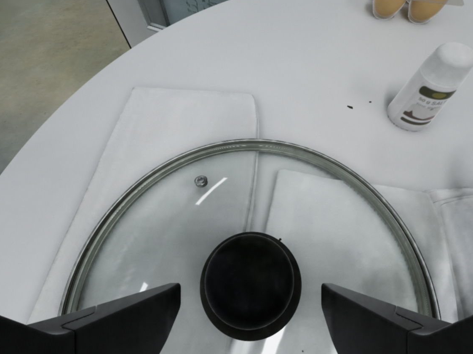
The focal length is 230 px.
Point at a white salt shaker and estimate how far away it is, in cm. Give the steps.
Position in the image: (413, 103)
Endpoints: (415, 71), (449, 99)
Size in the image = √((449 - 415)² + (99 - 71)²) = 44 px
Physical size ≈ 3.8 cm
Depth = focal length × physical size / size in the image = 230 × 3.8 / 44 = 19.9 cm
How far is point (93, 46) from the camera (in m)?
1.417
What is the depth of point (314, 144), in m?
0.227
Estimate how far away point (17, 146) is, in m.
1.085
